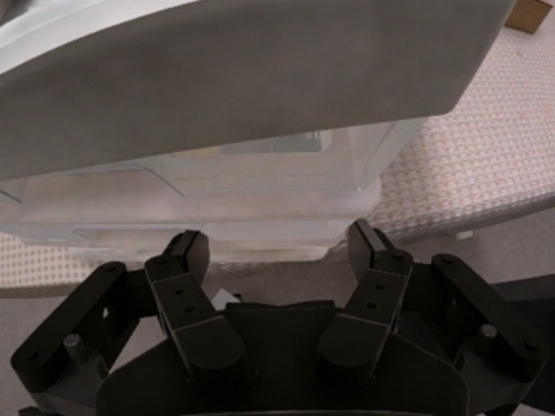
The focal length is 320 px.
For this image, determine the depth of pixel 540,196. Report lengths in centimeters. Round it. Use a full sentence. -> Seen from the camera, pixel 540,196 lies at a depth of 24 cm.
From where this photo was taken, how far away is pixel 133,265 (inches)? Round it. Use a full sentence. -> Pixel 133,265 has a depth from the camera of 9 in.
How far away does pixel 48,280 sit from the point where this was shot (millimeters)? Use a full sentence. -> Relative to the camera, pixel 48,280 sits at a depth of 222 mm.
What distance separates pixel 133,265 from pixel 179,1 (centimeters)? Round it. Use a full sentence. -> The vector from pixel 133,265 to pixel 179,1 has a length of 24 cm.
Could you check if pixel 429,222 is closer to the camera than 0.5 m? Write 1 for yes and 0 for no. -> 1
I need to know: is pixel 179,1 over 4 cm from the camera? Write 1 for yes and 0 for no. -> 0
